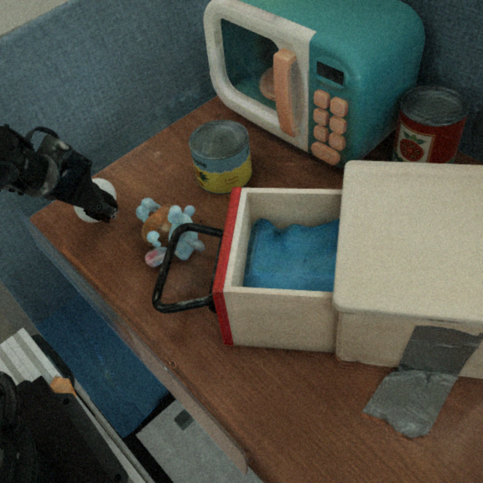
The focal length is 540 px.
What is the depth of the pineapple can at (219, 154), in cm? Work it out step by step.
Actual size ≈ 8.3 cm
Edges: (216, 119), (224, 194)
Size in the image = √((224 − 216)² + (194 − 119)²) = 75 px
Distance = focal length × actual size ÷ size in the image = 540 × 8.3 ÷ 75 = 59.8 cm
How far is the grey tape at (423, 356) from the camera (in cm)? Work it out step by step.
Actual size ≈ 4.5 cm
Edges: (401, 358), (451, 388)
Size in the image = √((451 − 401)² + (388 − 358)²) = 58 px
Distance = focal length × actual size ÷ size in the image = 540 × 4.5 ÷ 58 = 41.9 cm
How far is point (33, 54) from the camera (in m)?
0.62
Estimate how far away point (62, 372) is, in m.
0.48
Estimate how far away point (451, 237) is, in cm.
39.5
